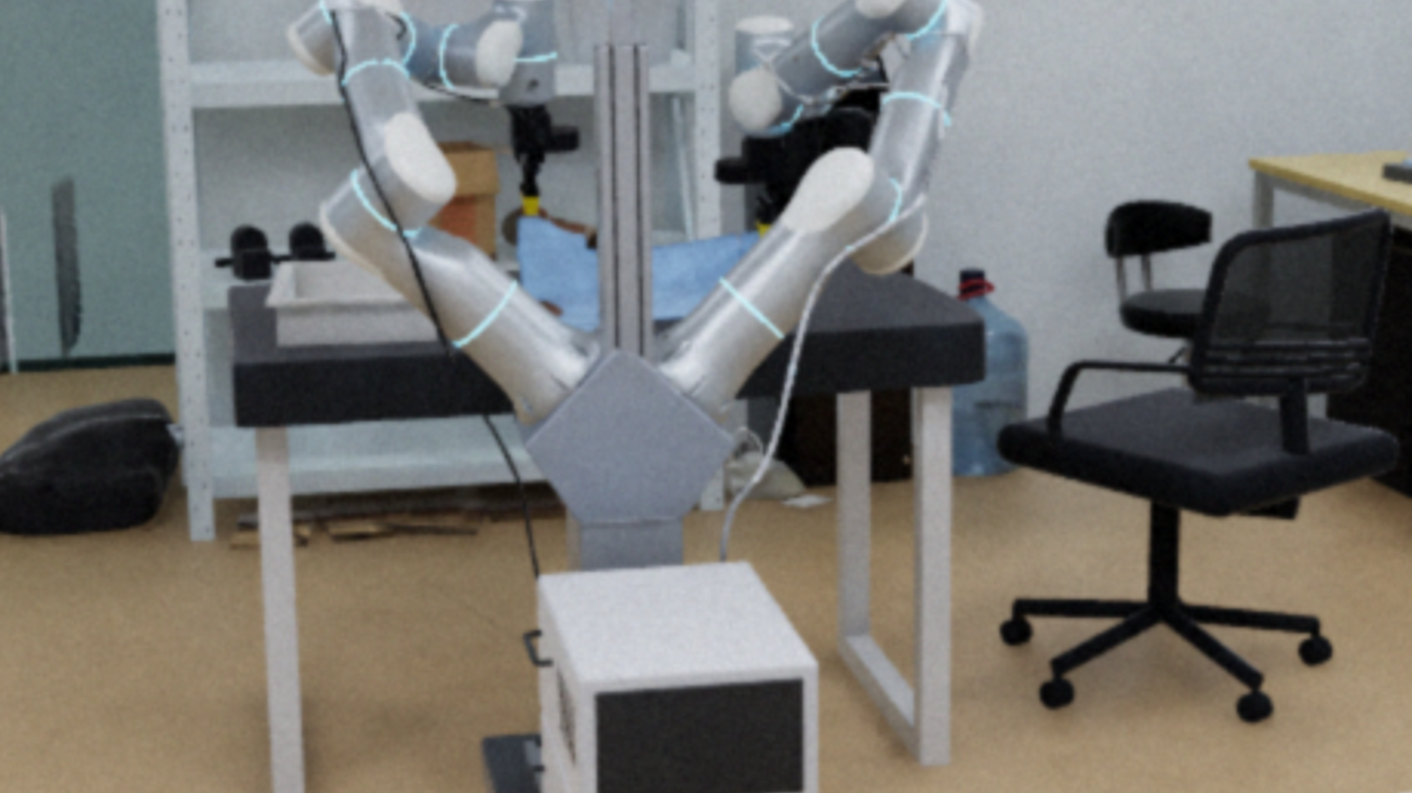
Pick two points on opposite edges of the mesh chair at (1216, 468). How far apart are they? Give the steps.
Real span ~ 61.5 cm
Endpoints: (1040, 470), (1393, 466)
Span in pixels = sqrt((1393 - 1040)**2 + (470 - 466)**2) = 353 px
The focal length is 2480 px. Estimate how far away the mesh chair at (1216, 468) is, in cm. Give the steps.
Distance from the camera = focal length * real span / span in pixels = 2480 * 61.5 / 353 = 432.1 cm
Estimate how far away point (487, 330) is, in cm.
347.7
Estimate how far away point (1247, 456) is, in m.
4.250
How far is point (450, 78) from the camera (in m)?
4.066
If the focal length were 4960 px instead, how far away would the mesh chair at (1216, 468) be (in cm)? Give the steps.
Distance from the camera = focal length * real span / span in pixels = 4960 * 61.5 / 353 = 864.1 cm
